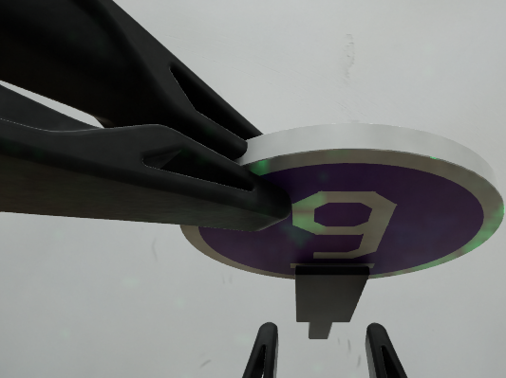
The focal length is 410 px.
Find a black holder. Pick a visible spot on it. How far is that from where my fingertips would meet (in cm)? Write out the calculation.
Where the fingertips would meet: at (325, 326), depth ≈ 12.1 cm
Black holder: at (339, 295), depth ≈ 10.6 cm
Forward = object depth - fingertip depth = 10.6 - 12.1 = -1.5 cm
Right of the fingertips ≈ 0.3 cm
Down from the fingertips ≈ -1.3 cm
Total distance = √(forward² + right² + down²) = √((-1.5)² + 0.3² + (-1.3)²) = 2.0 cm
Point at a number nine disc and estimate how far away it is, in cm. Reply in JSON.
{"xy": [404, 194], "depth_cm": 6.8}
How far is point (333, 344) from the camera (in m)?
0.515
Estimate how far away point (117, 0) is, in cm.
58.4
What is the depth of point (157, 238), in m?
0.522
